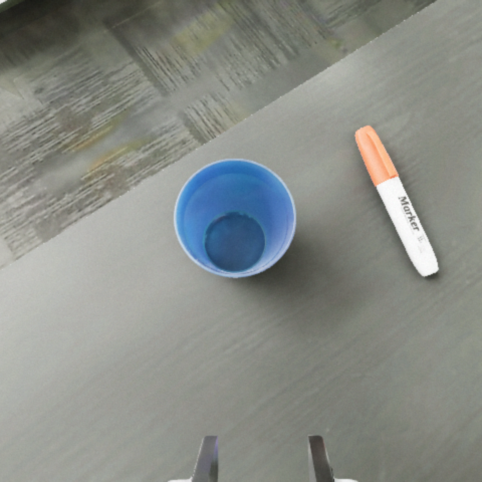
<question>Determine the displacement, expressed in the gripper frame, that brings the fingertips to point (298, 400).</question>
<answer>Right: 0.027m; down: 0.029m; forward: 0.111m</answer>
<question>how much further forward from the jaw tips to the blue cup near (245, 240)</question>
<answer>0.135m</answer>
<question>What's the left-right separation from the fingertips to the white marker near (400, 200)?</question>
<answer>Right: 0.113m</answer>
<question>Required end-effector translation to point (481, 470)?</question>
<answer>Right: 0.169m; down: 0.084m; forward: 0.110m</answer>
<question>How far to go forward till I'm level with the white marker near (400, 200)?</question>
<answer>0.140m</answer>
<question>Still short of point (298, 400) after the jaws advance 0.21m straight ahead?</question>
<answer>No</answer>
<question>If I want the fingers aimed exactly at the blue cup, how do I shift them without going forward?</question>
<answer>Left: 0.015m; up: 0.094m</answer>
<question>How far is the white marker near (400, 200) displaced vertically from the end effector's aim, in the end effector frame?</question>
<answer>Up: 0.127m</answer>
